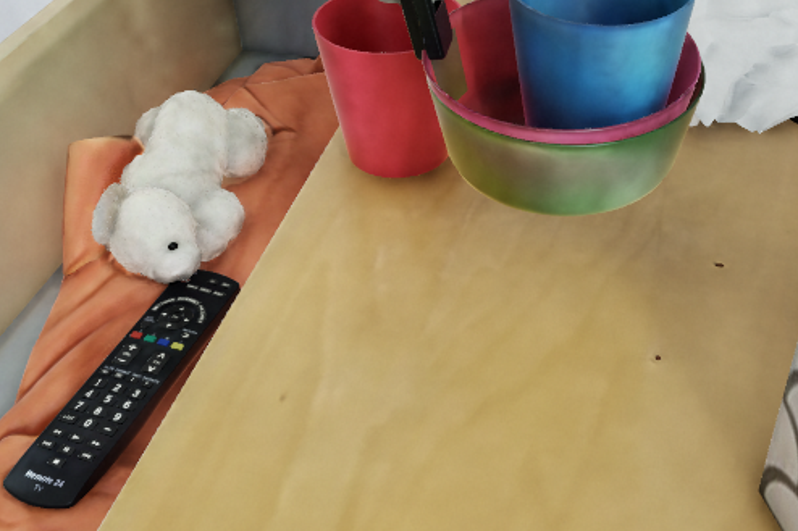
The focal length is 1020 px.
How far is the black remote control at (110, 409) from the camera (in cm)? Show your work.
Physical size: about 21.1 cm
Edge pixels: (28, 505), (225, 276)
Size in pixels = sqrt((225 - 28)^2 + (505 - 276)^2) = 302 px
Distance from the camera = focal length * physical size / size in pixels = 1020 * 21.1 / 302 = 71.3 cm
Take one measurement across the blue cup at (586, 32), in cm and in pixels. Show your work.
Physical size: about 7.1 cm
Edge pixels: (513, 42), (689, 20)
Size in pixels = sqrt((689 - 513)^2 + (42 - 20)^2) = 177 px
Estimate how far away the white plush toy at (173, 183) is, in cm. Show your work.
Physical size: about 9.4 cm
Edge pixels: (130, 162), (243, 217)
Size in pixels = sqrt((243 - 130)^2 + (217 - 162)^2) = 126 px
Distance from the camera = focal length * physical size / size in pixels = 1020 * 9.4 / 126 = 76.1 cm
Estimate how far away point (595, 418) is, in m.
0.417
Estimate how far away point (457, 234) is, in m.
0.510
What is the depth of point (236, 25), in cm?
110.3
